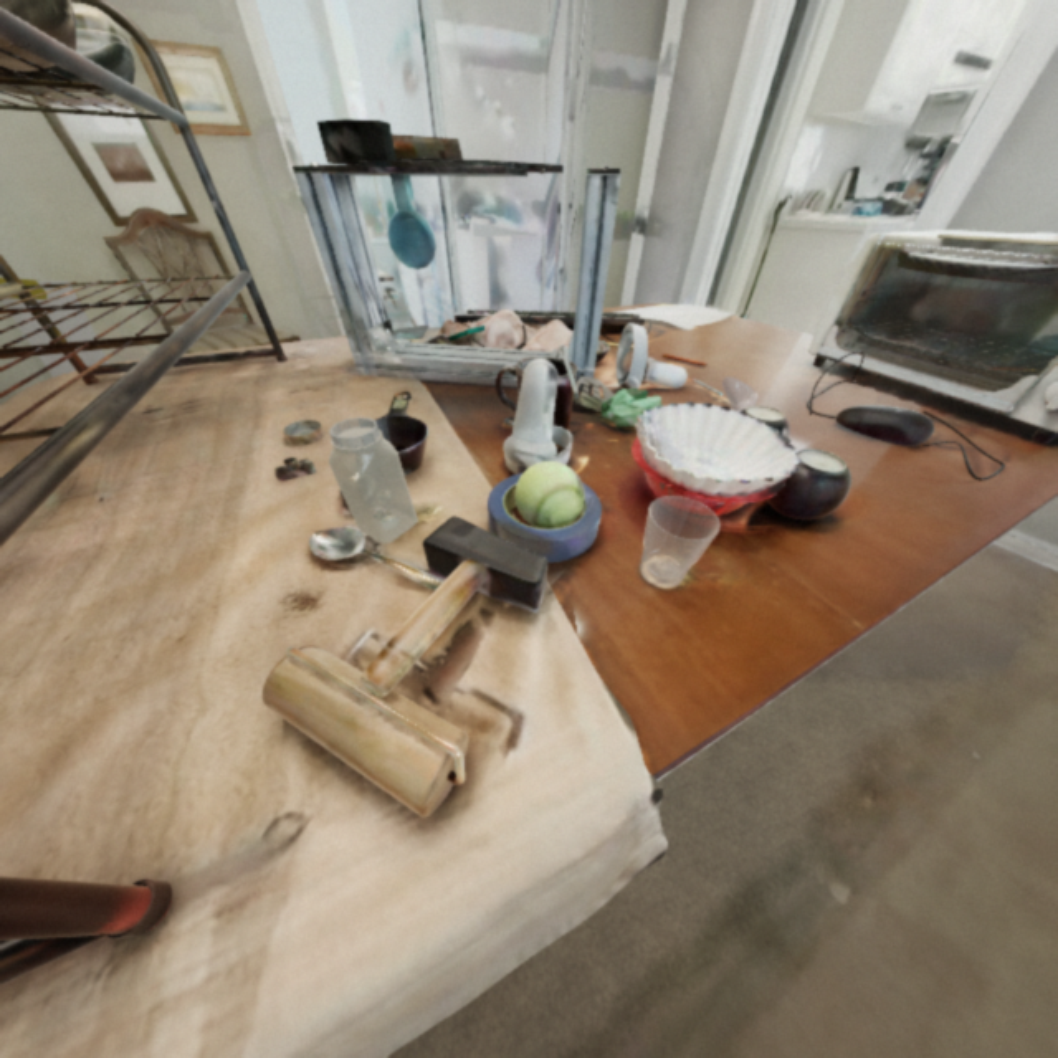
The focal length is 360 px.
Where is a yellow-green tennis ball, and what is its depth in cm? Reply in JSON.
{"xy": [546, 501], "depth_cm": 30.6}
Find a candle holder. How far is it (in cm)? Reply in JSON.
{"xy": [805, 501], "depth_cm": 33.8}
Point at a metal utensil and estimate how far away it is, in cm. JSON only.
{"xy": [346, 538], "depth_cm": 32.7}
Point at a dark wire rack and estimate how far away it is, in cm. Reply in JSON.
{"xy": [22, 498], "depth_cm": 14.6}
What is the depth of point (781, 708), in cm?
96.5
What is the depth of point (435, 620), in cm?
21.9
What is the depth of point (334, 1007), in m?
0.14
